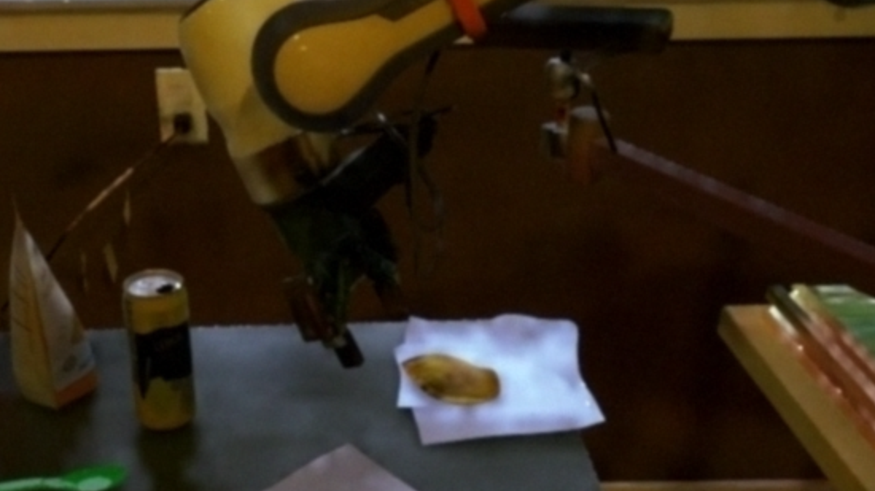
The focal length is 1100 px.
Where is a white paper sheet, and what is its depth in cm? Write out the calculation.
Location: (525, 405)
Edges: (401, 382), (577, 364)
Size in the image = √((577 - 401)² + (382 - 364)²) = 177 px
Physical size ≈ 17.8 cm
Distance from the camera = focal length × physical size / size in the image = 1100 × 17.8 / 177 = 110.6 cm
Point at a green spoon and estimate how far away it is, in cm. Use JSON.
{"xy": [94, 483], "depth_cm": 94.6}
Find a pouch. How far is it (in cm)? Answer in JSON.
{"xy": [54, 336], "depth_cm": 101.4}
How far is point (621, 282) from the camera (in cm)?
180.2
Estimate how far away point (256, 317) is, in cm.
183.5
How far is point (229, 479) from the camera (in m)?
0.953
